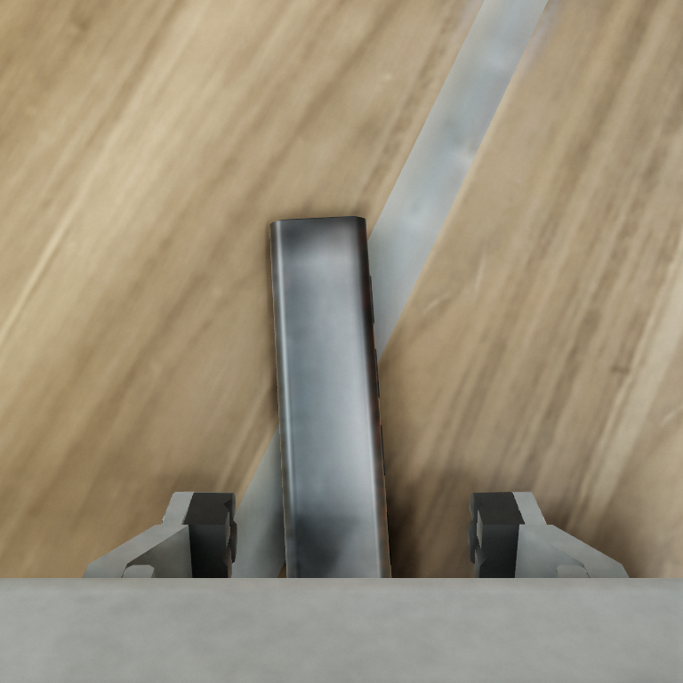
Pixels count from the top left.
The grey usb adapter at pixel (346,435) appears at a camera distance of 0.212 meters.
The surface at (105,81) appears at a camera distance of 0.240 meters.
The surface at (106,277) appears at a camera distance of 0.229 meters.
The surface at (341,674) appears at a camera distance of 0.121 meters.
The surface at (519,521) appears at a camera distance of 0.178 meters.
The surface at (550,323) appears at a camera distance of 0.230 meters.
